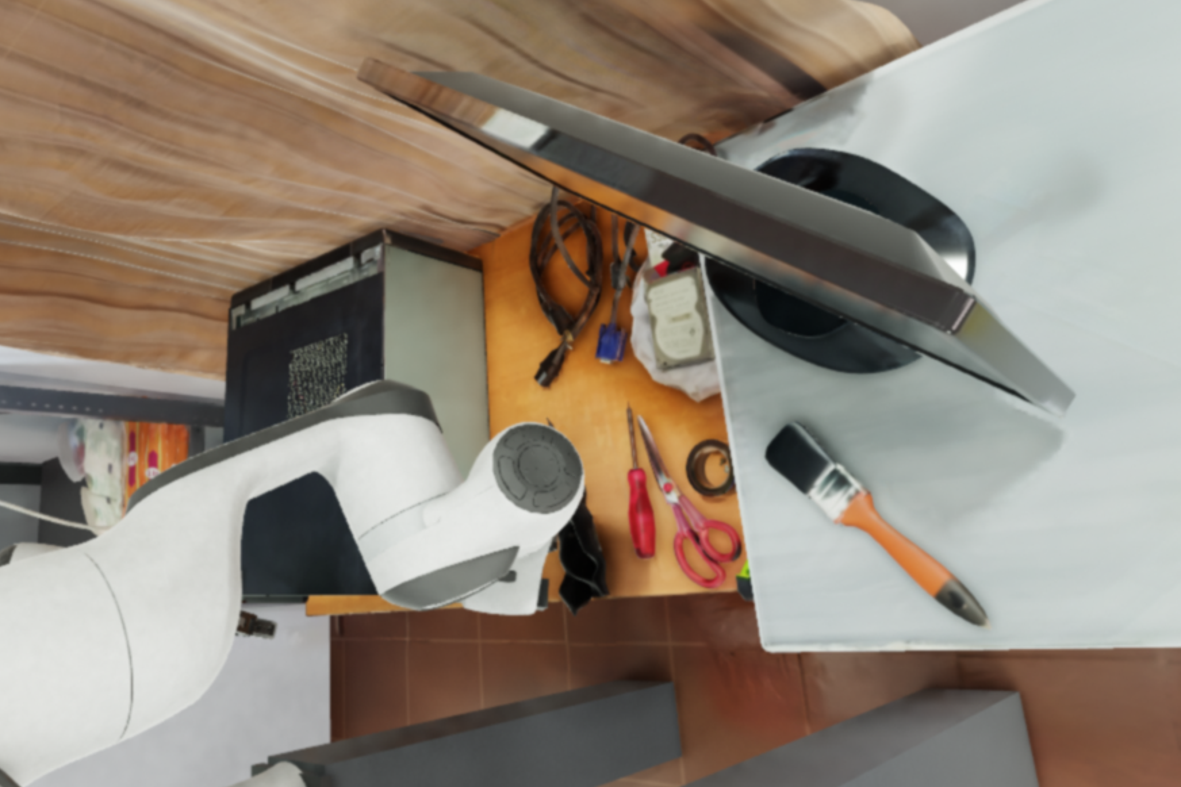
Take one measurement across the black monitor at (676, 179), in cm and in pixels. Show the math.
Actual span ≈ 41.1 cm
Edge pixels: (460, 71), (1048, 365)
Apparent span = sqrt((1048 - 460)^2 + (365 - 71)^2) = 657 px
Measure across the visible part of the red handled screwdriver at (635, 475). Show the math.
Actual span ≈ 17.2 cm
Edge pixels: (627, 407), (646, 558)
Apparent span = sqrt((646 - 627)^2 + (558 - 407)^2) = 152 px
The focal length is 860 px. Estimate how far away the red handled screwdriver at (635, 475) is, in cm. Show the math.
Distance = focal length * actual span / apparent span = 860 * 17.2 / 152 = 97.3 cm
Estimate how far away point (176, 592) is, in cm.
46.9
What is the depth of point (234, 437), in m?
1.242
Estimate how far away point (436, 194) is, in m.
1.034
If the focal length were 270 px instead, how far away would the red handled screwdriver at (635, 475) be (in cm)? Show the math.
Distance = focal length * actual span / apparent span = 270 * 17.2 / 152 = 30.6 cm
